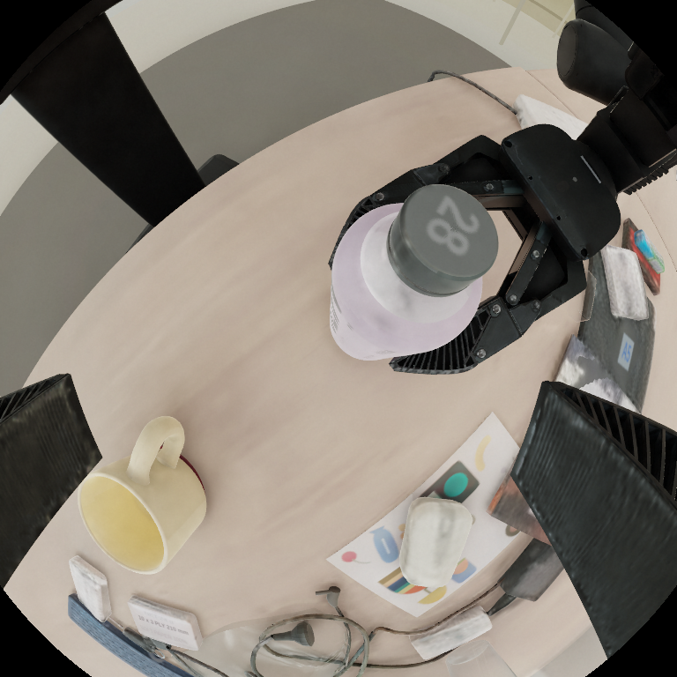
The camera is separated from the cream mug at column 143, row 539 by 18cm.
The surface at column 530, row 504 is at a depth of 5cm.
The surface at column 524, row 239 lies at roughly 14cm from the camera.
